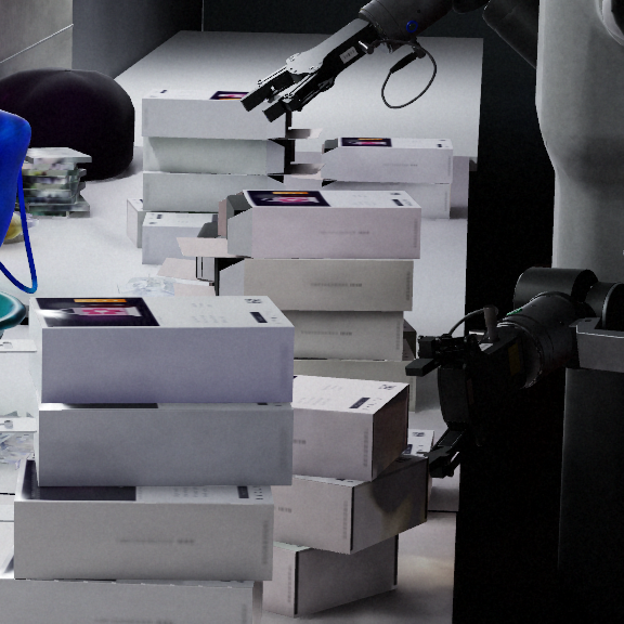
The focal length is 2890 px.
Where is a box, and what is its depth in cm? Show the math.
Pixel: (164, 436)
Endpoints: (33, 435), (292, 441)
Apparent size = sqrt((292 - 33)^2 + (441 - 435)^2) = 259 px
Real size ≈ 16.4 cm
Distance from the camera = focal length * real size / apparent size = 2890 * 16.4 / 259 = 183.0 cm
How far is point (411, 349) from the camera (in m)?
2.936
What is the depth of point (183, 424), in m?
1.829
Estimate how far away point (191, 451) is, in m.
1.832
